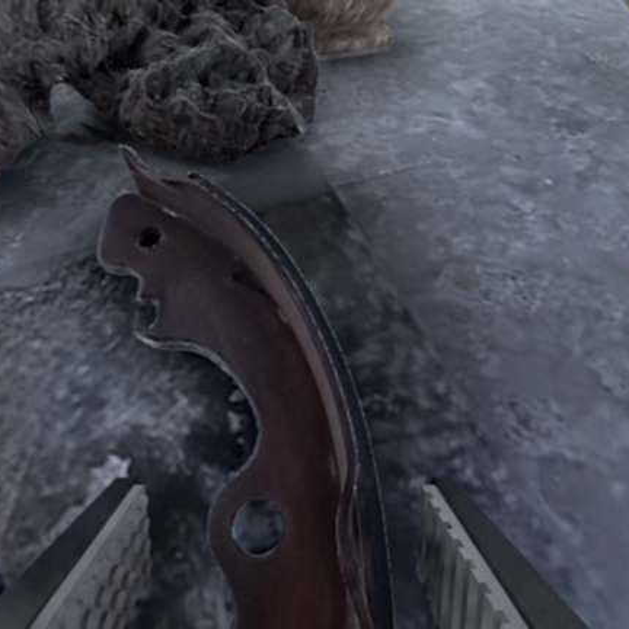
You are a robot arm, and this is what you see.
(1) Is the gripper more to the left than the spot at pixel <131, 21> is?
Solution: No.
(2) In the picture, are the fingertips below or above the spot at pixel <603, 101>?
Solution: In the picture, the fingertips are below the spot at pixel <603, 101>.
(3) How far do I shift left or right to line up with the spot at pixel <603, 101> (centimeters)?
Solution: 16.2cm to the right.
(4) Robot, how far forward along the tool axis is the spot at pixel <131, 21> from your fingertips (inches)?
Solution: 3.1in more.
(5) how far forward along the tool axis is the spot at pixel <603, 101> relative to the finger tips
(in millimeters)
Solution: Close to 115mm.
